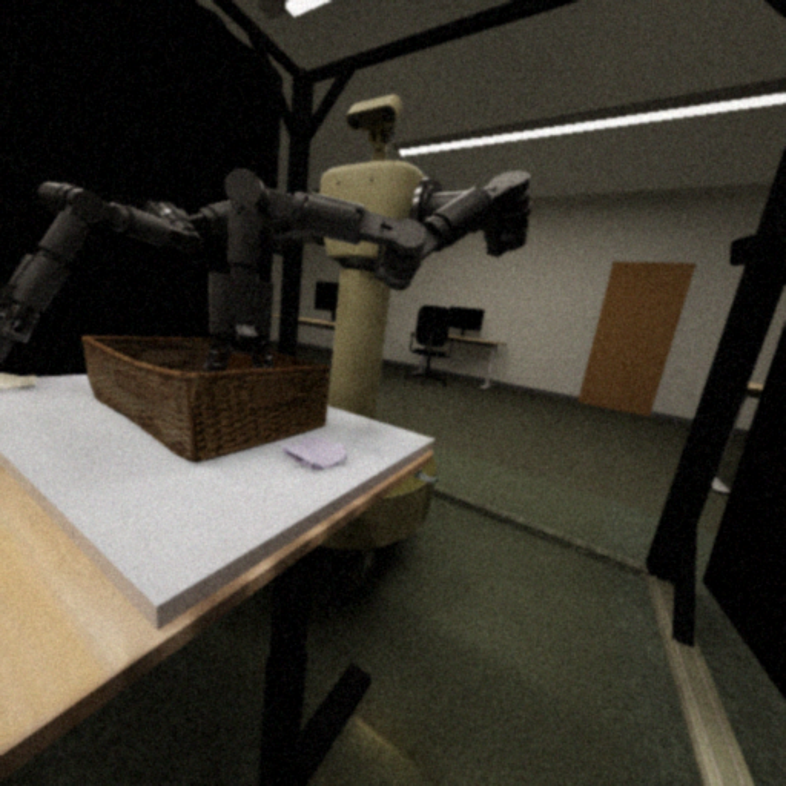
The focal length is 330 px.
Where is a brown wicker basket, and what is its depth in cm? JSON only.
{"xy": [152, 398], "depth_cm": 47.6}
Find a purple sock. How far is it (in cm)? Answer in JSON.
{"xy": [320, 459], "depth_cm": 48.0}
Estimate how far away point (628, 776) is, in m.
0.664
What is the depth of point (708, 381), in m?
1.119
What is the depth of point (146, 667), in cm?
22.6
